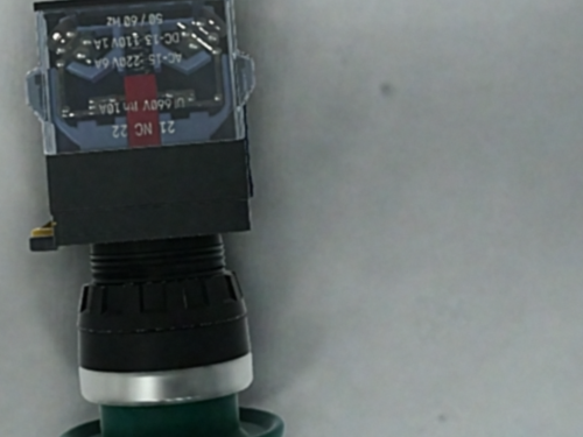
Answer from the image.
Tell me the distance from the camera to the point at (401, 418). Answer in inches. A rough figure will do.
8

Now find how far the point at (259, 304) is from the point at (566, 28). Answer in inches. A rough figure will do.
3

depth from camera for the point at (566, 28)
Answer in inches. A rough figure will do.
8

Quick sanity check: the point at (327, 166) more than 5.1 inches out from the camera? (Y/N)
Y

